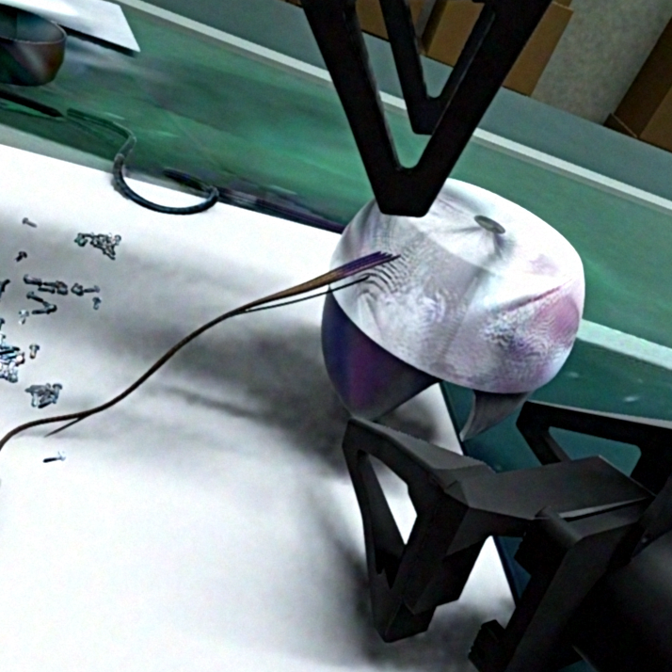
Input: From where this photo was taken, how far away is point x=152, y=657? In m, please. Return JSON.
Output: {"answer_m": 0.177}
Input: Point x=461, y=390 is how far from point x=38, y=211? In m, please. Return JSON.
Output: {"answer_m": 0.257}
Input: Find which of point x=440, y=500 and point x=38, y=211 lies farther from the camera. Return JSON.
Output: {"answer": "point x=38, y=211"}
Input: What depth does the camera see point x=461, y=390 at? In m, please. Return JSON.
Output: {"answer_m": 0.349}
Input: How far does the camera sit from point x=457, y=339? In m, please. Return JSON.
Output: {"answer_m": 0.220}
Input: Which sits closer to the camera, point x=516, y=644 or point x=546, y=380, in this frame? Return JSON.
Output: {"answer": "point x=516, y=644"}
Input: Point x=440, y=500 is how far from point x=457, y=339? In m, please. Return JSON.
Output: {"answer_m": 0.069}
